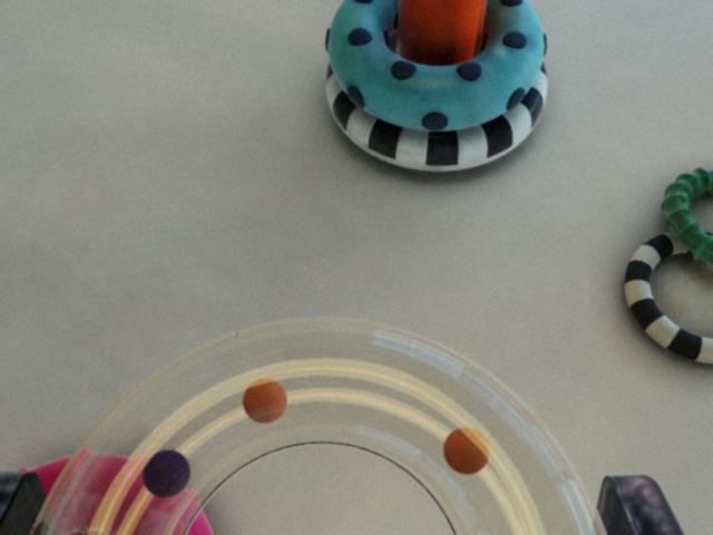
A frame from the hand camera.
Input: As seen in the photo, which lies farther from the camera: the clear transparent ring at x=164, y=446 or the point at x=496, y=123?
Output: The point at x=496, y=123.
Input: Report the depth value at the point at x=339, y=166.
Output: Approximately 0.333 m.
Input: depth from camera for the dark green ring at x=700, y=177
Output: Approximately 0.309 m.
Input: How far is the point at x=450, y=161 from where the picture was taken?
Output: Approximately 0.313 m.
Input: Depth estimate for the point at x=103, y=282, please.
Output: Approximately 0.302 m.
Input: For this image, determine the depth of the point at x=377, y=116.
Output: Approximately 0.306 m.
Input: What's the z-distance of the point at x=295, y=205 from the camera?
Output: Approximately 0.322 m.
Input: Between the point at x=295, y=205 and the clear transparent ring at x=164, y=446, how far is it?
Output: Approximately 0.228 m.
